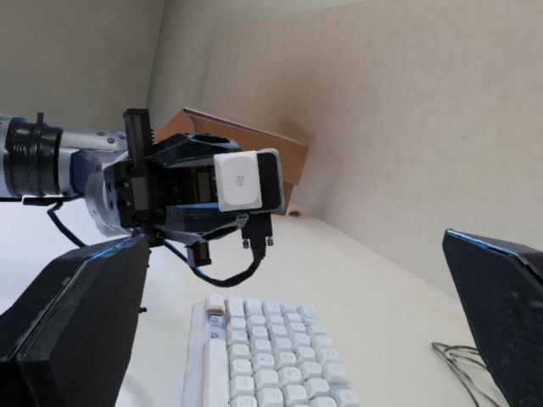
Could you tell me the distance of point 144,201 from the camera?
0.206m

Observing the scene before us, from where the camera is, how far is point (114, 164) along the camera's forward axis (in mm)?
198

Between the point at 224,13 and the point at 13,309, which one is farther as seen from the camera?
the point at 224,13

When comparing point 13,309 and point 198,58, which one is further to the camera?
point 198,58

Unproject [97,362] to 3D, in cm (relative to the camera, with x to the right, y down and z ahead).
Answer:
(-3.2, 2.9, 6.9)

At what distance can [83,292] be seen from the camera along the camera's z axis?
0.214 ft

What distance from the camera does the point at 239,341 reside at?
0.309 metres

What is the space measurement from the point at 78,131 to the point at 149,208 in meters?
0.153

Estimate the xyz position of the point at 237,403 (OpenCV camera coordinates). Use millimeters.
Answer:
(-22, 129, 242)

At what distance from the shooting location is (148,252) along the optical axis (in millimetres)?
104

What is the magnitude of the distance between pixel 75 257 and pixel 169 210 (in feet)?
0.363

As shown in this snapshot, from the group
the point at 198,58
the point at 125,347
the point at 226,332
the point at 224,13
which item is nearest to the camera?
the point at 125,347

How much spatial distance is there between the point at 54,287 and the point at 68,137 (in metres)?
0.280

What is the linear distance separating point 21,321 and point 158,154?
13.9cm

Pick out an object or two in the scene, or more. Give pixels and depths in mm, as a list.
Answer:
- keycap [241,186]: 147 mm

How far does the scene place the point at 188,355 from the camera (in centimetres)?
30.2

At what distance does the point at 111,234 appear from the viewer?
0.288 metres

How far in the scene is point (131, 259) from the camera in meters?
0.090
